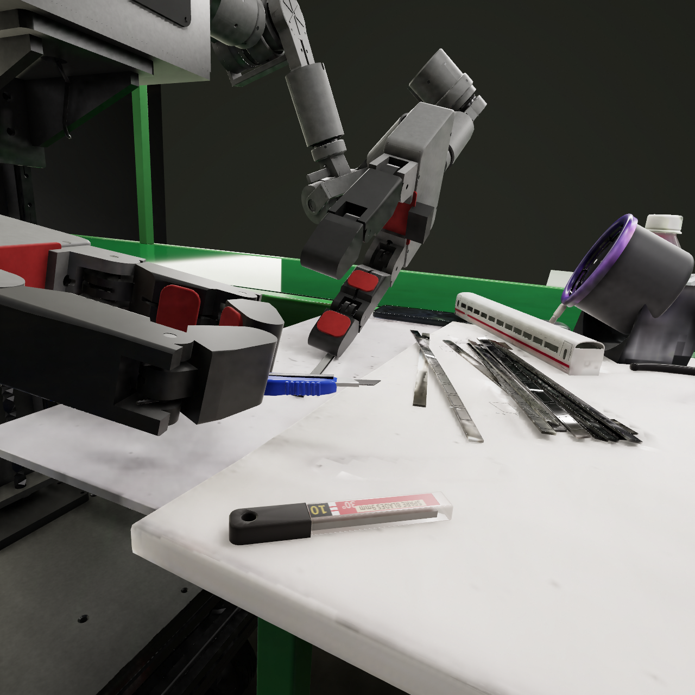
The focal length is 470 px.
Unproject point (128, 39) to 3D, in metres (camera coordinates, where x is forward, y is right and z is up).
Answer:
(0.511, -0.238, 0.335)

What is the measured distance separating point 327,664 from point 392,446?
3.041 feet

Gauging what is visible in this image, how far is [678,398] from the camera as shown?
0.422 m

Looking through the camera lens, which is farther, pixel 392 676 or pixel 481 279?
pixel 481 279

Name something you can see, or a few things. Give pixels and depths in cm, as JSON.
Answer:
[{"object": "blue utility knife", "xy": [298, 386], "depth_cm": 27.7}, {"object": "black diagonal cutting pliers", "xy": [645, 367], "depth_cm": 49.5}, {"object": "long thin strip", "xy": [521, 402], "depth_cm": 37.1}, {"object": "long white railway carriage", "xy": [551, 351], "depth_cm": 49.4}]

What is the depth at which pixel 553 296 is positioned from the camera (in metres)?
1.156

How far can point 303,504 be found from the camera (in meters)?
0.215

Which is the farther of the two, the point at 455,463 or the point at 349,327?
the point at 349,327

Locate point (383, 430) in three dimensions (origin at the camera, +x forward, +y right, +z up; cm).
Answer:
(31.7, 2.4, -5.6)

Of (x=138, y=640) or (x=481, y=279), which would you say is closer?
(x=138, y=640)

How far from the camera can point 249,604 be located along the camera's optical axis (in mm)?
184

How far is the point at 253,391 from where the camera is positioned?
0.251 metres

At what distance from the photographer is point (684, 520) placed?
0.238 metres

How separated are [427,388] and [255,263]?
1.155 m

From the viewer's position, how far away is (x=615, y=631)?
168mm

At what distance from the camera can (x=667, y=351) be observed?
51.8cm

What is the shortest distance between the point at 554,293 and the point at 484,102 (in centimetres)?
64.1

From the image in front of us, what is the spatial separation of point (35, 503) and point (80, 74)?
65.7cm
